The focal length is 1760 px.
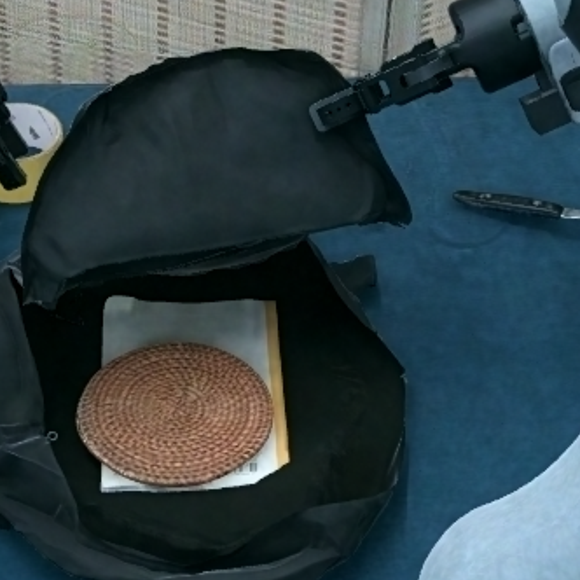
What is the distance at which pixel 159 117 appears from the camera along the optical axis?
4.321 feet

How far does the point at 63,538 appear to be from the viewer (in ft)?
4.242

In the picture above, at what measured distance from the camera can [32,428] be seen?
1387 mm

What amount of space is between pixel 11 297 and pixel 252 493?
28.5 centimetres

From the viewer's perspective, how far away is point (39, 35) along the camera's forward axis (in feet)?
6.342

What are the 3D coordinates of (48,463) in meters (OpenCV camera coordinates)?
(-0.180, 0.129, 1.320)

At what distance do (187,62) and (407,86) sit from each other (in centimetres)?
17.4

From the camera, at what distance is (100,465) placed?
1.383m

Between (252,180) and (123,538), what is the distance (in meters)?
0.283

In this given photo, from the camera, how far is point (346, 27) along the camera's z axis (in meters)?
1.764

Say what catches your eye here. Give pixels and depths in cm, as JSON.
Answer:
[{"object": "black backpack", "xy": [222, 152], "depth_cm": 132.4}, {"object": "white booklet", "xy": [163, 324], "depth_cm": 148.1}, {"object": "round brown woven placemat", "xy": [130, 416], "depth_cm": 139.4}, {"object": "ladle", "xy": [500, 203], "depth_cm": 160.5}]

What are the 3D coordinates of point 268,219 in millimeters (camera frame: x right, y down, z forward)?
(-17, -54, 1333)

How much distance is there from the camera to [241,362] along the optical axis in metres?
1.442

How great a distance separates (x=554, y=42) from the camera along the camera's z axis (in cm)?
128.1
